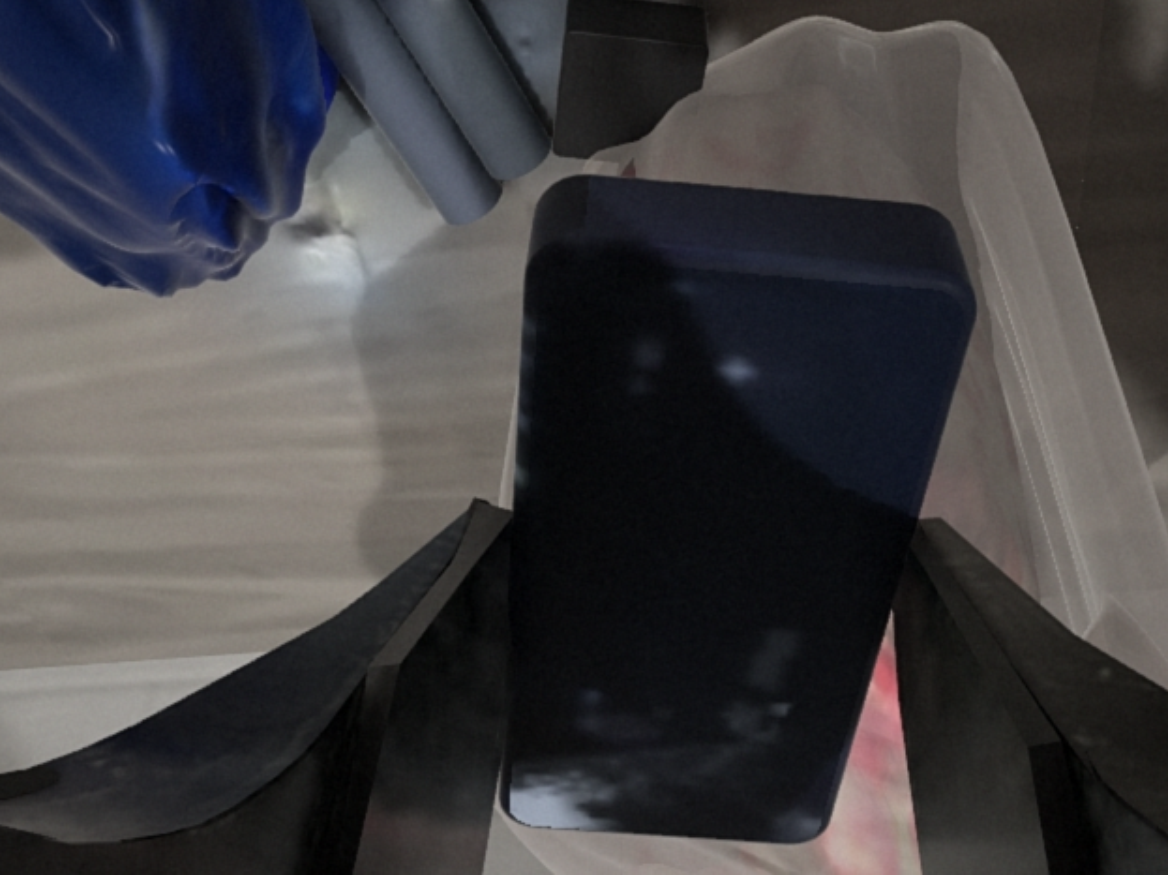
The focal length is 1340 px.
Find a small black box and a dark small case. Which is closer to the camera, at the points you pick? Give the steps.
Small black box: at (610, 90), depth ≈ 42.2 cm
Dark small case: at (769, 366), depth ≈ 12.1 cm
Compare the depths: 12.1 < 42.2
Closer: dark small case
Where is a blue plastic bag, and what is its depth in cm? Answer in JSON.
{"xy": [160, 36], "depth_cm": 31.2}
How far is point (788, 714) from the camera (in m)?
0.149
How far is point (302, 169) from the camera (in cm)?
39.4
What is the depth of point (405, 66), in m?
0.421
